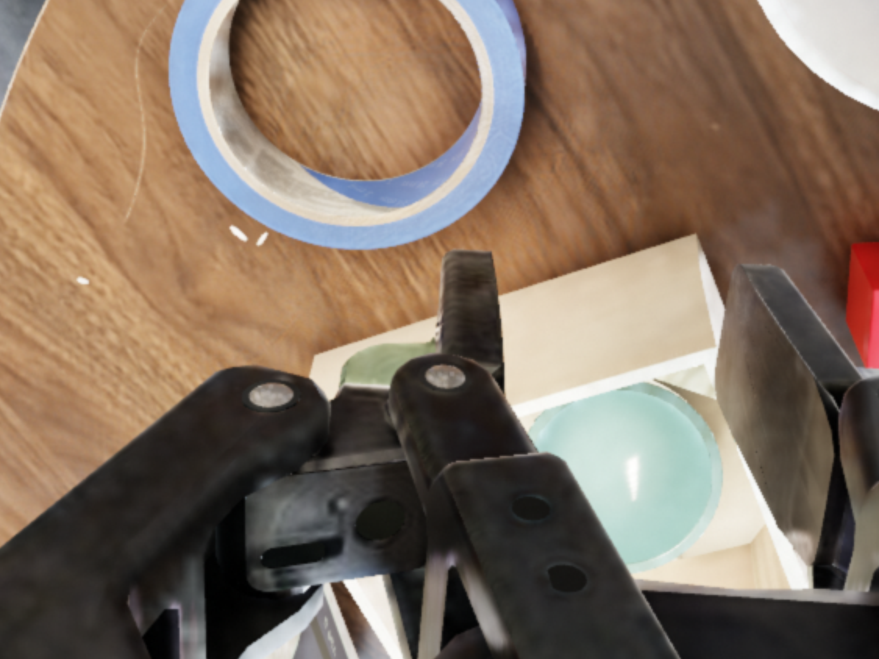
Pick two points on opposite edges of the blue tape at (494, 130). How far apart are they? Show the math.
True size ≈ 9.8 cm
Edges: (168, 71), (526, 71)
Size in pixels = 526 - 168 = 358 px
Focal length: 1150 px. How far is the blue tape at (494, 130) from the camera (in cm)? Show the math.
Depth = focal length * true size / size in pixels = 1150 * 9.8 / 358 = 31.5 cm
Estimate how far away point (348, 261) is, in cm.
37.1
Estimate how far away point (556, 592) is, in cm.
8.6
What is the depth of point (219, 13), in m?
0.307
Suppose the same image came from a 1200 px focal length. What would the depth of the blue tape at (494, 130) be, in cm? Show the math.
Depth = focal length * true size / size in pixels = 1200 * 9.8 / 358 = 32.8 cm
